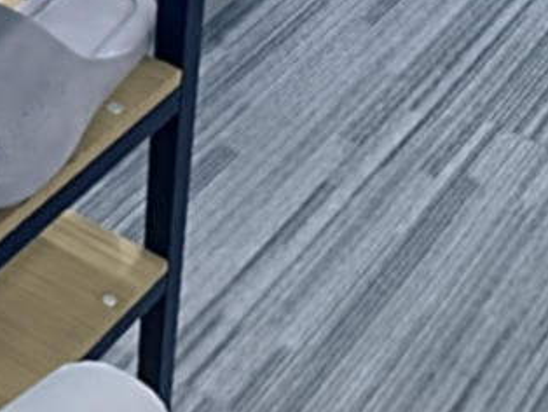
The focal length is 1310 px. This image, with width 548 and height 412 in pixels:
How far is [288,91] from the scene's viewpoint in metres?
1.67

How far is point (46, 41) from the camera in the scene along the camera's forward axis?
0.76 meters

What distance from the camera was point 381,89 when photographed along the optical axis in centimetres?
168.8

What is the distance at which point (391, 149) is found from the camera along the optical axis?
1603mm

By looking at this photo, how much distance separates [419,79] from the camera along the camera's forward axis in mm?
1713

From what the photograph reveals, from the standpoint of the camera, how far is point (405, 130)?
64.30 inches

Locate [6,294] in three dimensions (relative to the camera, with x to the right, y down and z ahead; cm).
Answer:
(-19.8, 6.5, 95.2)

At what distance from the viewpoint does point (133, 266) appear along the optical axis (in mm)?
987

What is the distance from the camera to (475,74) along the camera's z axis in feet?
5.69

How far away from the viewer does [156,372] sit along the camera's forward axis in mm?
1089
